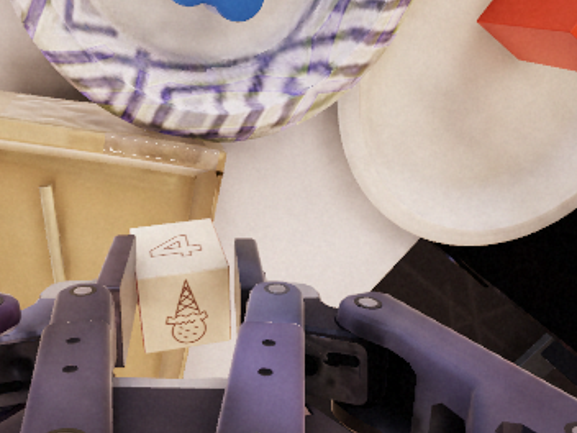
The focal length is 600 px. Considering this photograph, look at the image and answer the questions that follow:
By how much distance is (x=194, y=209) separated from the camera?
0.852 feet

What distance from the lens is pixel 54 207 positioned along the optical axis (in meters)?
0.25

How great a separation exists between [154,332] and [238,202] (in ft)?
0.36

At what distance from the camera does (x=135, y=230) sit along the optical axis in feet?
0.61

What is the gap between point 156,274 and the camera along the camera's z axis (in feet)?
0.55

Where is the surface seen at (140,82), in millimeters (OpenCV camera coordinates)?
(-56, -49, 216)

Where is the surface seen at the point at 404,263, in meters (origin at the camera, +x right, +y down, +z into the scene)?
(0.218, 0.092, 1.235)

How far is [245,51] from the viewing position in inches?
9.74

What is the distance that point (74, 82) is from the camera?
8.05 inches

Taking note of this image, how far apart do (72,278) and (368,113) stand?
5.95 inches

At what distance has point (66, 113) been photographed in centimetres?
21.3

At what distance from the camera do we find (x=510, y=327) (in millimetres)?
1369

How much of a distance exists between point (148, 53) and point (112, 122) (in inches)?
1.36

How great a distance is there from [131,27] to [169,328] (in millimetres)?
125
